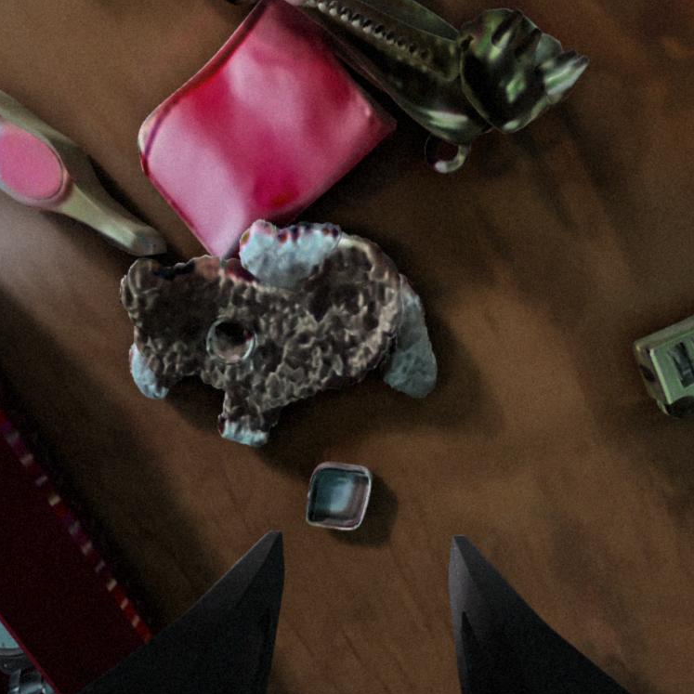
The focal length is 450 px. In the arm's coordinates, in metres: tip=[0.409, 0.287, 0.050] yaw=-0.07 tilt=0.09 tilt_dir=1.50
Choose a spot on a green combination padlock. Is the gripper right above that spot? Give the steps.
Green combination padlock: at (685, 365)
Where the gripper would land: (368, 496)
Error right in the picture ≈ 0.074 m
Error up in the picture ≈ 0.043 m
Picture right, in the arm's axes = (cos(yaw), sin(yaw)) = (cos(-0.07), sin(-0.07)) = (0.998, -0.070)
Picture up, in the arm's axes = (-sin(yaw), cos(yaw)) = (0.070, 0.998)
Move = error right × picture right + error up × picture up = 0.074 × (0.998, -0.070) + 0.043 × (0.070, 0.998) = (0.077, 0.038) m
Goal = tip + move = (0.409, 0.287) + (0.077, 0.038) = (0.486, 0.325) m
Length of the move = √(0.077² + 0.038²) = 0.086 m
Lined up (within 0.02 m)? 0.086 ≥ 0.02, so no
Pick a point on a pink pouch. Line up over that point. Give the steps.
Pink pouch: at (267, 97)
Where the gripper would land: (368, 496)
Error right in the picture ≈ -0.023 m
Error up in the picture ≈ 0.100 m
Picture right, in the arm's axes = (cos(yaw), sin(yaw)) = (cos(-0.07), sin(-0.07)) = (0.998, -0.070)
Picture up, in the arm's axes = (-sin(yaw), cos(yaw)) = (0.070, 0.998)
Move = error right × picture right + error up × picture up = -0.023 × (0.998, -0.070) + 0.100 × (0.070, 0.998) = (-0.016, 0.101) m
Goal = tip + move = (0.409, 0.287) + (-0.016, 0.101) = (0.393, 0.388) m
Length of the move = √((-0.016)² + 0.101²) = 0.102 m
Lined up before moving (within 0.02 m)? 0.102 ≥ 0.02, so no
